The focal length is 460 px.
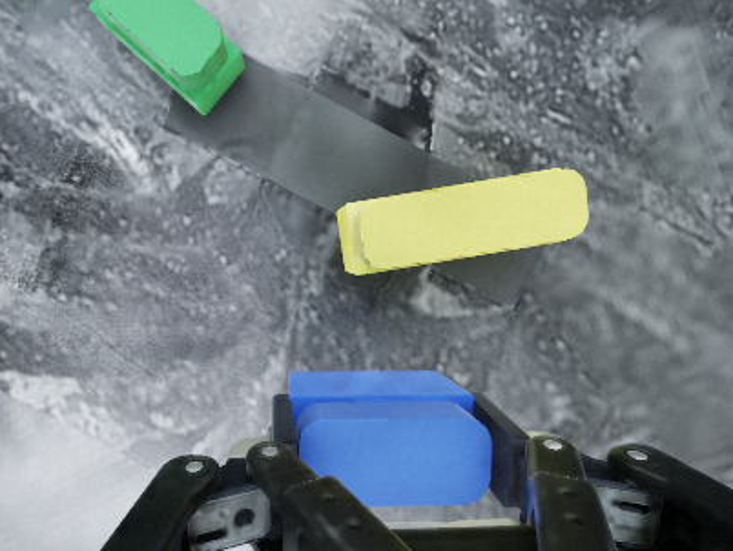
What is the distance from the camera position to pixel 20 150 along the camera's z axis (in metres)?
0.21

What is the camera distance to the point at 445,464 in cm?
14.1

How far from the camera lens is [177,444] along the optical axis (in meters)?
0.23

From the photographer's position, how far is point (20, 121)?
0.690 feet

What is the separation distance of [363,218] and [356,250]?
22mm

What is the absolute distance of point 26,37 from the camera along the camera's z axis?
209 millimetres

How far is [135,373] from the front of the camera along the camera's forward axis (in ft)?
0.74

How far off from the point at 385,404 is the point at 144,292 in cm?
14.4

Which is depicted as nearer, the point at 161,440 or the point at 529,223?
the point at 529,223

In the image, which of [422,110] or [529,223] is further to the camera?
[422,110]

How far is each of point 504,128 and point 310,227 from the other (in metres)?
0.11

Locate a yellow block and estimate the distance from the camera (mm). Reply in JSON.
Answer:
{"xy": [378, 234], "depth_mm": 186}

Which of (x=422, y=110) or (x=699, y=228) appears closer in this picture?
(x=422, y=110)

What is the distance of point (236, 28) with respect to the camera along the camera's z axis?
22.6cm

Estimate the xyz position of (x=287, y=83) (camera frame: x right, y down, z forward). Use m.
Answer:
(-0.041, -0.094, 0.231)

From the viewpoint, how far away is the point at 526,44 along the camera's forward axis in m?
0.25

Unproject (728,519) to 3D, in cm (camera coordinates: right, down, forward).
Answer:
(7.1, 4.9, 10.2)
